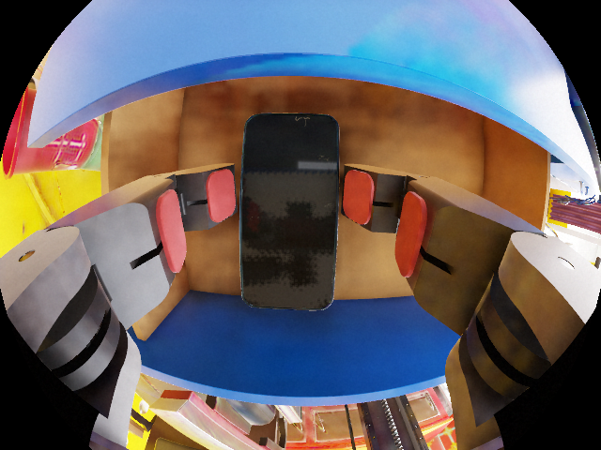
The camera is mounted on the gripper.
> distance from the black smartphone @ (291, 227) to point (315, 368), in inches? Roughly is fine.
roughly 4 in
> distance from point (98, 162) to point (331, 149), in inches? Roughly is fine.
roughly 31 in
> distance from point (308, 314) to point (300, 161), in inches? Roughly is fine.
roughly 6 in
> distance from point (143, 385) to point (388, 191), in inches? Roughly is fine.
roughly 29 in
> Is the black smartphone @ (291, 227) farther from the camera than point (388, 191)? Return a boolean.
true
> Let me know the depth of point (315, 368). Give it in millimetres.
roughly 133 mm
